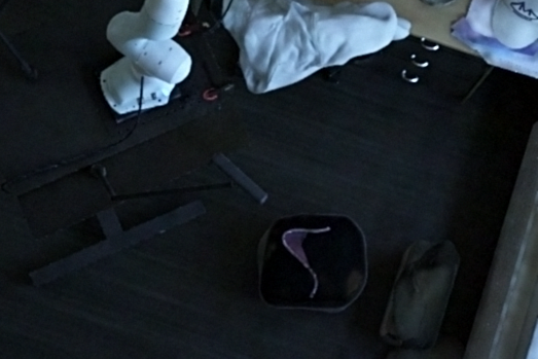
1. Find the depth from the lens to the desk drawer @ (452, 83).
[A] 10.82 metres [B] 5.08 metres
[B] 5.08 metres
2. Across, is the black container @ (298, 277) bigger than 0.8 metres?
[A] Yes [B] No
[B] No
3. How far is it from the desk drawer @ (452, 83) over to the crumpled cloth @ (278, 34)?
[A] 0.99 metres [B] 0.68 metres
[A] 0.99 metres
